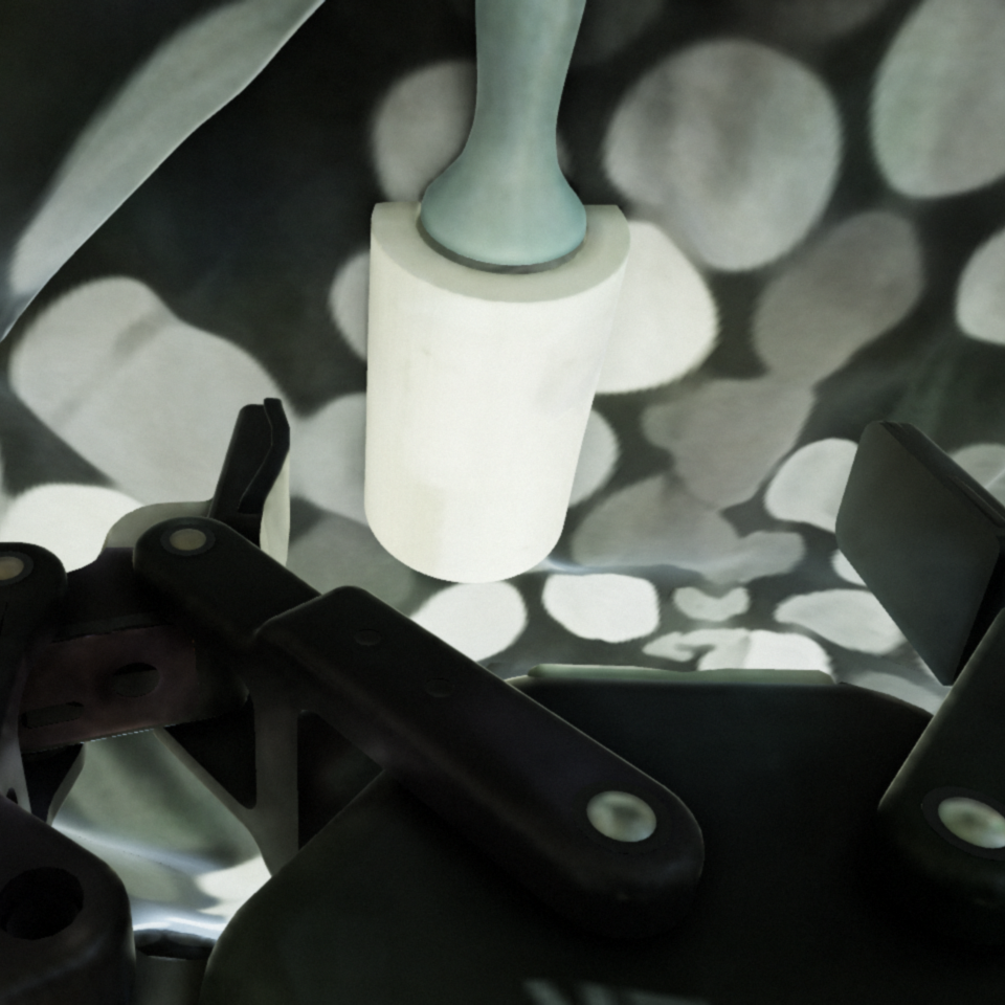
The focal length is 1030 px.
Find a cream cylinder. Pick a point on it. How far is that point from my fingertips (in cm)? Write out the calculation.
Where the fingertips would meet: at (553, 435), depth ≈ 17.0 cm
Cream cylinder: at (452, 496), depth ≈ 27.4 cm
Forward = object depth - fingertip depth = 27.4 - 17.0 = 10.4 cm
Right of the fingertips ≈ -0.8 cm
Down from the fingertips ≈ 0.9 cm
Total distance = sqrt(forward^2 + right^2 + down^2) = sqrt(10.4^2 + (-0.8)^2 + 0.9^2) = 10.5 cm
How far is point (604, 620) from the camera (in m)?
0.396
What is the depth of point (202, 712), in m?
0.117
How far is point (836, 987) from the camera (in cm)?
6.9
